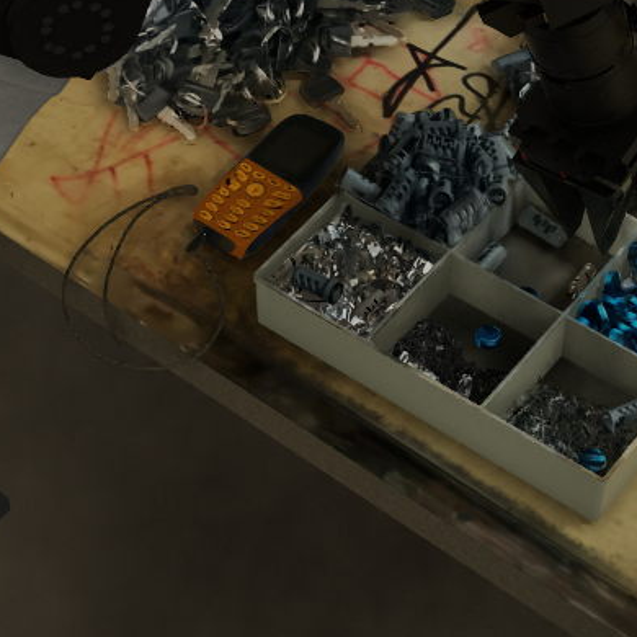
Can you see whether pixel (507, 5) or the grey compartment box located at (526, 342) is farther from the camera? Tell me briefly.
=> The grey compartment box located at (526, 342) is further away.
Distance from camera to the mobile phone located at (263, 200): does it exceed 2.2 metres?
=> Nope
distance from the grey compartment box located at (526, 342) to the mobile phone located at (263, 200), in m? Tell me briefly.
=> About 0.19 metres apart.
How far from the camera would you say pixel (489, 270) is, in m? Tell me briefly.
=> Roughly 1.37 metres from the viewpoint.
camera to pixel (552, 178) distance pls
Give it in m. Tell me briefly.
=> Looks like 1.29 metres.
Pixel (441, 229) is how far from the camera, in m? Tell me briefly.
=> It's 1.35 metres away.
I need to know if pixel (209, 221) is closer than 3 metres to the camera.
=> Yep
